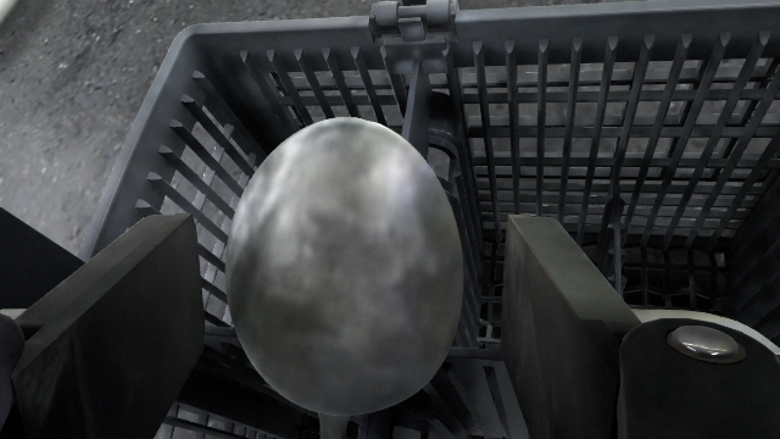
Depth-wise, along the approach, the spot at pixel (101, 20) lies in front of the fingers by 27.1 cm.
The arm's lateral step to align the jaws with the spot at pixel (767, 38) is 8.1 cm right.
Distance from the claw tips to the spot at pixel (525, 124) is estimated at 9.1 cm.
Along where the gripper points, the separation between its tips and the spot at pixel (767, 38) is 3.7 cm.
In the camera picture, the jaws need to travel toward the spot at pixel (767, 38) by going up.
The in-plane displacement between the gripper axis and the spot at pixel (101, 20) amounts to 15.6 cm left and 4.4 cm up.
